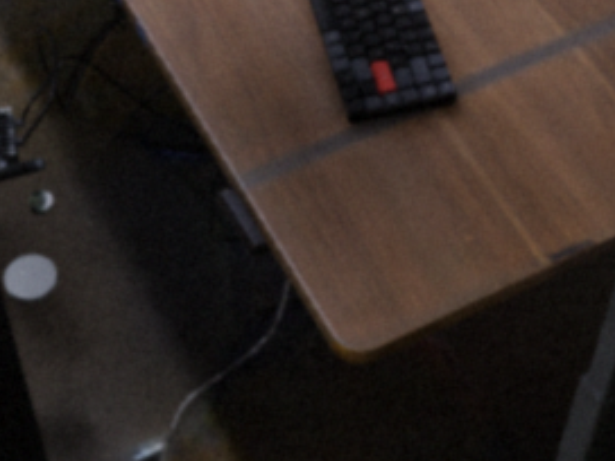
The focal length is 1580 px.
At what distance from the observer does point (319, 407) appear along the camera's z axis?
94.74 inches

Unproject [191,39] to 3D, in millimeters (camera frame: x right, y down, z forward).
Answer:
(-124, -203, 1675)

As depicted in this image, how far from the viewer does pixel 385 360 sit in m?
2.454

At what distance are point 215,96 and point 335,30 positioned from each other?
147 millimetres

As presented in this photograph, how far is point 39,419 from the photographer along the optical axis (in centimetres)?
239.0

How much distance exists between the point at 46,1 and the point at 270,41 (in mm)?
1291

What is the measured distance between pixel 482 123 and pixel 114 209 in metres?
1.114

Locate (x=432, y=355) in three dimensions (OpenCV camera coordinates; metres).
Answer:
(0.193, 0.193, 2.459)

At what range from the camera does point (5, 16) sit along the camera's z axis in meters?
2.846

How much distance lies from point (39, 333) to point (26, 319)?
34mm

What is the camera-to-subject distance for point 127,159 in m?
2.667

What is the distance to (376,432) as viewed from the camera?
238.4 cm

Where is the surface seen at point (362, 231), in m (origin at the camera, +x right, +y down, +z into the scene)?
(0.053, 0.001, 1.538)

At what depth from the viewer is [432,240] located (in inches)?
60.36

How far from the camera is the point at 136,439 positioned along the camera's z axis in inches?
93.42

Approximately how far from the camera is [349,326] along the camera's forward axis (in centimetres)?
147.8
